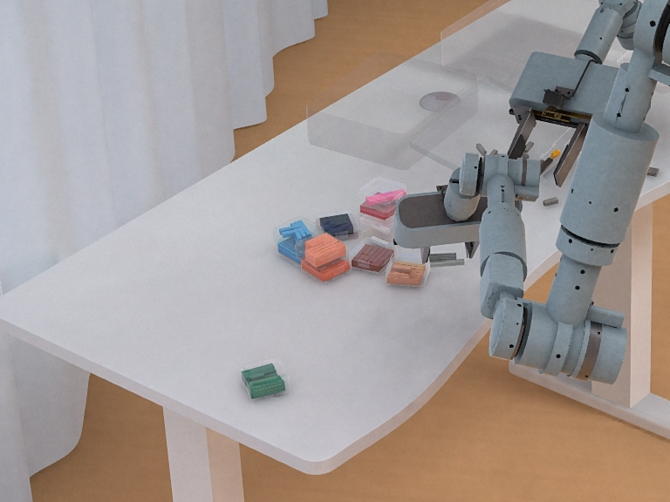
<question>Give the depth of the spot at (233,460) relative to the camera. Measure in metres.</question>
<answer>3.45 metres</answer>
<question>Give the depth of the spot at (441,98) relative to the camera. Measure in metres.</question>
<answer>3.80 metres</answer>
<question>Give the depth of the spot at (445,303) relative to the camera. Measure in metres.</question>
<answer>3.32 metres</answer>
<question>Give the depth of the spot at (449,364) relative to the camera. Measure in metres.</question>
<answer>3.21 metres</answer>
<question>Give the depth of the spot at (184,293) relative to the camera. Measure in metres.</question>
<answer>3.38 metres</answer>
<question>Give the depth of the spot at (645,297) relative to the camera. Measure in metres.</question>
<answer>4.21 metres</answer>
<question>I want to know how far the spot at (441,98) is from the spot at (449,364). Measure in metres.</question>
<answer>0.70 metres</answer>
<question>How far off is the spot at (437,310) from whoever took this picture? Measure in metres.</question>
<answer>3.31 metres</answer>
